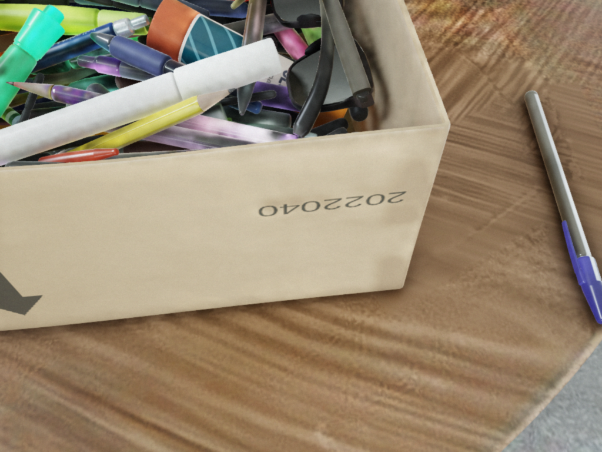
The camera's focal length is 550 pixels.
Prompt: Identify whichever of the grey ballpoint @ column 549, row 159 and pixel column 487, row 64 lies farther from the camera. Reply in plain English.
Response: Checking the grey ballpoint @ column 549, row 159 against pixel column 487, row 64, the farther from the camera turns out to be pixel column 487, row 64.

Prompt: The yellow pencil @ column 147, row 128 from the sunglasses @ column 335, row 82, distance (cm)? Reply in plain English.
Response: The distance of the yellow pencil @ column 147, row 128 from the sunglasses @ column 335, row 82 is about 8.7 cm.

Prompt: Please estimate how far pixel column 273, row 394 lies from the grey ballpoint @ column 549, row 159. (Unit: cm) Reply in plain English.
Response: Taking depth into account, pixel column 273, row 394 and the grey ballpoint @ column 549, row 159 are 19.3 cm apart.

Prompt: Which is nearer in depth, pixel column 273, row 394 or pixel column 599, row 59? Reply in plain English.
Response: Measured from the camera, the closer of pixel column 273, row 394 and pixel column 599, row 59 is pixel column 273, row 394.

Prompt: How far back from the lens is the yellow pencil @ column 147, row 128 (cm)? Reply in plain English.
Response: The camera sees the yellow pencil @ column 147, row 128 at a depth of 22.8 cm.

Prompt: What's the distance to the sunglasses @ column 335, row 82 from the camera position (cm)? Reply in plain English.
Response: The z-distance from the camera to the sunglasses @ column 335, row 82 is 25.3 cm.

